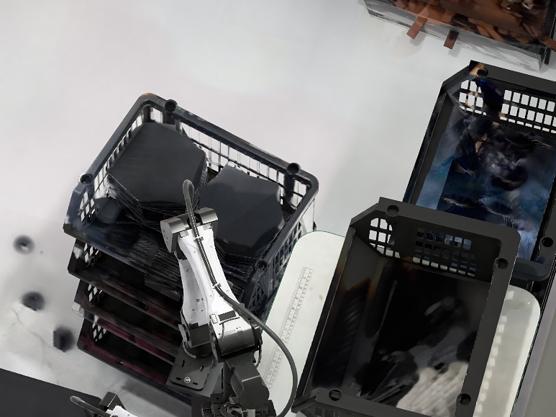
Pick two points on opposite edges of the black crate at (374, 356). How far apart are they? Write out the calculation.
True size ≈ 35.8 cm
Edge pixels: (323, 307), (490, 352)
Size in pixels = √((490 - 323)² + (352 - 307)²) = 173 px
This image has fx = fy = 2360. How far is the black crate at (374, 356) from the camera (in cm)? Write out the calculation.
Depth = focal length · true size / size in pixels = 2360 · 35.8 / 173 = 488.4 cm
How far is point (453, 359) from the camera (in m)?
4.727
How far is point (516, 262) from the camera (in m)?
4.833
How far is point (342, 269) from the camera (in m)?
4.750
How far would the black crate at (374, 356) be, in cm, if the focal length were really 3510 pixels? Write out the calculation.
Depth = focal length · true size / size in pixels = 3510 · 35.8 / 173 = 726.3 cm
